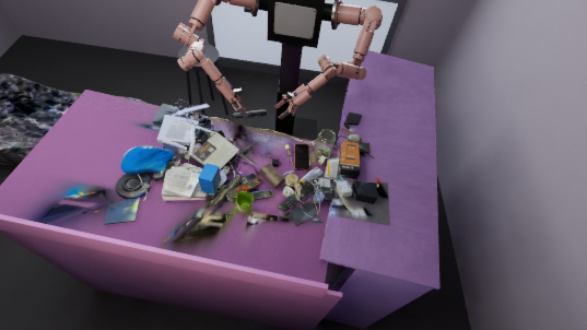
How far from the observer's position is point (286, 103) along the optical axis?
7.400 ft

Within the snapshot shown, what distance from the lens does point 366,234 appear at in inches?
54.53

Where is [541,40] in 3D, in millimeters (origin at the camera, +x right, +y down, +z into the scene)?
(1555, -777, 1903)

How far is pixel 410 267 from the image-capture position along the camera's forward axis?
4.303ft

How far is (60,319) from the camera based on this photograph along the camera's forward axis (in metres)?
2.078

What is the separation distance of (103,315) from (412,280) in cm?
197.7

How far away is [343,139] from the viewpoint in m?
1.702

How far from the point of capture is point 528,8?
6.756 ft

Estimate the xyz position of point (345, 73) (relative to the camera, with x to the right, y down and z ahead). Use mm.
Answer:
(266, -453, 1578)

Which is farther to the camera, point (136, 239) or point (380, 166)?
point (380, 166)

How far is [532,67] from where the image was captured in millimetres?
1947

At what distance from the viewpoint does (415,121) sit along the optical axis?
183.5 cm

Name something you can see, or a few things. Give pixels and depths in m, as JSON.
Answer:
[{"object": "blue box", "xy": [212, 181], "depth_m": 1.343}, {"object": "grey mat", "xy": [377, 212], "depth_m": 1.452}, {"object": "brown cylinder", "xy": [266, 171], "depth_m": 1.514}, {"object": "blue cloth", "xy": [149, 162], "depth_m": 1.446}, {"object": "black box", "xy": [363, 191], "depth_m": 1.441}, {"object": "black smartphone", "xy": [302, 160], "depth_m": 1.616}]

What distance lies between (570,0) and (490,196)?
1.261m

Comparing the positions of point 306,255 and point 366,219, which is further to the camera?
point 366,219

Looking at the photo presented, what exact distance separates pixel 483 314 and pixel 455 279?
1.162ft

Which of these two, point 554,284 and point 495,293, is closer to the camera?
point 554,284

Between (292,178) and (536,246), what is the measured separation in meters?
1.487
